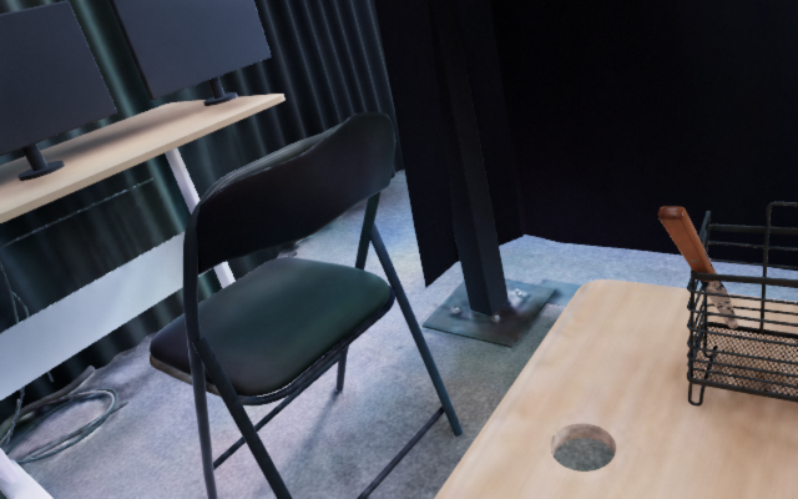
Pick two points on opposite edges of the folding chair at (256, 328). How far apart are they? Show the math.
Physical size ≈ 50.5 cm
Endpoints: (150, 353), (406, 295)
Size in pixels = √((406 − 150)² + (353 − 295)²) = 262 px
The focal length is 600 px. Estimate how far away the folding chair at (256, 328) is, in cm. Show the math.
Distance = focal length × physical size / size in pixels = 600 × 50.5 / 262 = 115.6 cm
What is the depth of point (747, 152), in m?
1.288
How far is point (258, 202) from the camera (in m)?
0.800
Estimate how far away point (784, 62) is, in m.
1.164
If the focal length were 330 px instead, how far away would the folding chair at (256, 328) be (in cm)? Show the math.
Distance = focal length × physical size / size in pixels = 330 × 50.5 / 262 = 63.6 cm
